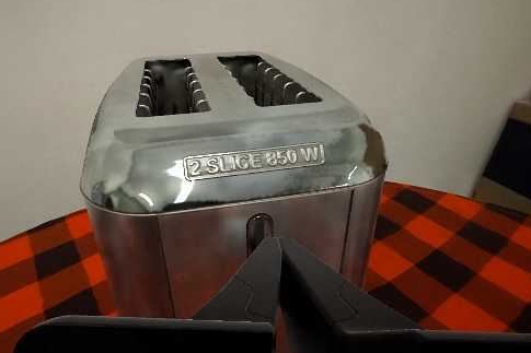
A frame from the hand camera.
How far does the hand need to go straight ahead to be even with the spot at pixel (231, 231)? Answer in centimetres. Round it.
2 cm.
Distance the end effector must still advance to come level with the spot at pixel (102, 45)?
a: 32 cm
b: 19 cm
a
how much sideways and how much vertical for the gripper to target the spot at pixel (102, 45)
a: left 20 cm, up 10 cm
b: right 20 cm, down 10 cm
c: right 20 cm, up 10 cm
d: left 20 cm, down 10 cm
a
